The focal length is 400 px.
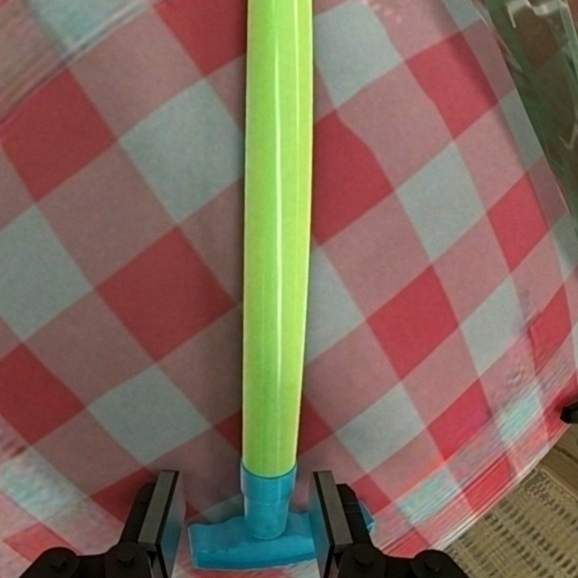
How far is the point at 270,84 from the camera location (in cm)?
8.8

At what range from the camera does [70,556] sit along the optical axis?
0.078 metres

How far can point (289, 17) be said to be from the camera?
0.273 feet

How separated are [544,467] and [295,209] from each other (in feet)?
1.464

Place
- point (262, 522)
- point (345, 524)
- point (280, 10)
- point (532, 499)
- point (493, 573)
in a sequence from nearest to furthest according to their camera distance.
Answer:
1. point (280, 10)
2. point (345, 524)
3. point (262, 522)
4. point (493, 573)
5. point (532, 499)

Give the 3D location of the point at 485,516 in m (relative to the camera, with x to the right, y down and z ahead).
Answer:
(0.243, 0.278, 0.391)

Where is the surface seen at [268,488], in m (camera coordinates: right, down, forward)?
(-0.005, 0.065, 0.119)

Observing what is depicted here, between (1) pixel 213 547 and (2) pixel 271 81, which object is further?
(1) pixel 213 547

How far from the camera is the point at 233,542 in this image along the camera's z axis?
127mm

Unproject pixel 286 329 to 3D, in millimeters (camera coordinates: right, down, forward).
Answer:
(-1, 11, 105)

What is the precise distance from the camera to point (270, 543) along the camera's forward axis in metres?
0.135

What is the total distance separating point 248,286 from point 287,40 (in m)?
0.065

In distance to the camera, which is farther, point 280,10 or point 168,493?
point 168,493

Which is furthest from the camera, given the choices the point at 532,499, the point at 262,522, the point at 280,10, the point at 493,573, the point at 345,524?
the point at 532,499

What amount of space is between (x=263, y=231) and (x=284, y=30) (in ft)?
0.171

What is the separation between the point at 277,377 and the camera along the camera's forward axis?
4.26 inches

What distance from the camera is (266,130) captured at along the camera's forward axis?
0.091 metres

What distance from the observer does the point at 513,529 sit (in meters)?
0.353

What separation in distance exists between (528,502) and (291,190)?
0.478 meters

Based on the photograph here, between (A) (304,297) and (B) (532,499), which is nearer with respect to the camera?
(A) (304,297)

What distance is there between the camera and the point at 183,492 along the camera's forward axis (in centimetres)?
12.9

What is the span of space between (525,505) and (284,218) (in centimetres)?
47.4

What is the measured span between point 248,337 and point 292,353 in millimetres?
13
